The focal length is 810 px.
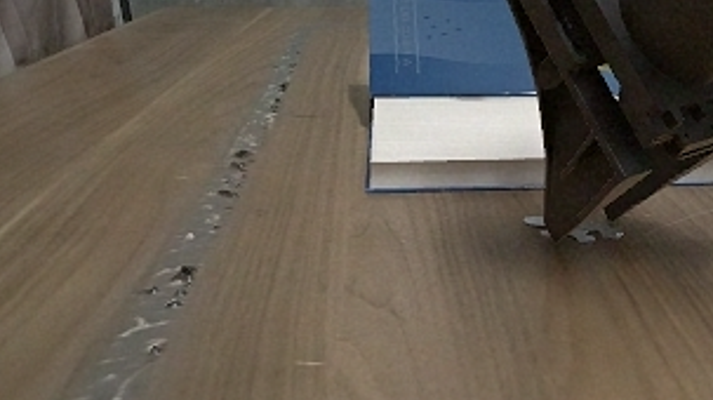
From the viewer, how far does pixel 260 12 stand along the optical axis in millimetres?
1326

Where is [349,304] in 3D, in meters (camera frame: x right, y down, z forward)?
(-0.002, 0.044, 0.343)

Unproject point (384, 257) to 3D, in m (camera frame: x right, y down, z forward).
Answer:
(0.014, 0.028, 0.389)

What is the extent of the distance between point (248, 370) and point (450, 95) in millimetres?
364

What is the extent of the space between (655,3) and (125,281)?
25.4 cm

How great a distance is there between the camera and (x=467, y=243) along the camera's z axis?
400mm

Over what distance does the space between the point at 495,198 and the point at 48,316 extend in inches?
9.23

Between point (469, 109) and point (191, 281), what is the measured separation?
274mm

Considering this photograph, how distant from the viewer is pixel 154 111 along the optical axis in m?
0.696

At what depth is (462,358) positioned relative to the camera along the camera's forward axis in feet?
0.963

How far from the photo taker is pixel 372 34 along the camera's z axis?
2.171 ft

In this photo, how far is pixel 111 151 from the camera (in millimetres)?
585

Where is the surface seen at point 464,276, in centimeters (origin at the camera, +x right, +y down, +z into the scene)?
(4.9, 3.4, 36.3)

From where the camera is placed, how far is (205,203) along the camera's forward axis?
47.6 cm

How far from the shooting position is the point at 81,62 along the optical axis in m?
0.921

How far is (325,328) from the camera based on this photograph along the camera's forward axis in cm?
32.4

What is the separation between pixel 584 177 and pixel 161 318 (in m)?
0.192
